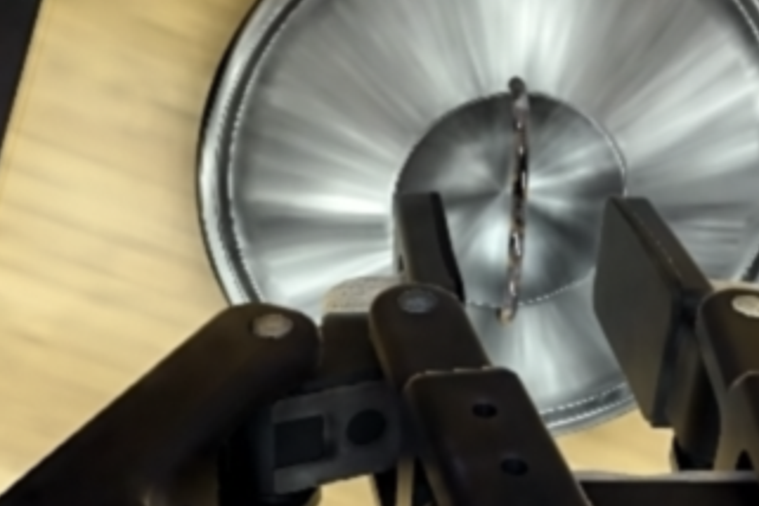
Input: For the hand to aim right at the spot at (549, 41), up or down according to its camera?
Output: up
